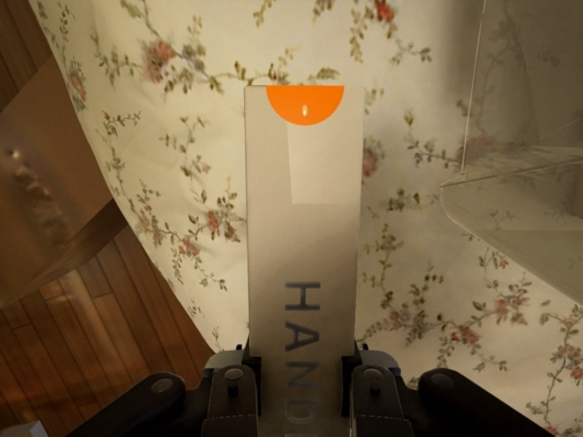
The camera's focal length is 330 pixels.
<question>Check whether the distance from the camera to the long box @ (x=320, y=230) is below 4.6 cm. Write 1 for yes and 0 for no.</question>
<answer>0</answer>
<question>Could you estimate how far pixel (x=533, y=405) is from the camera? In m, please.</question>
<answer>0.372</answer>
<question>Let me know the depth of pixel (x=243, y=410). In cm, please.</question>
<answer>8.2</answer>
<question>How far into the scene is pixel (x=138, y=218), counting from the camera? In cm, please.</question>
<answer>41.0</answer>
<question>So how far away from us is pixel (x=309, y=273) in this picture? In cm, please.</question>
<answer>10.1</answer>
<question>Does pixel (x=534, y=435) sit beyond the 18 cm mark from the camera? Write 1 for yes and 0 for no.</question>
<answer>0</answer>
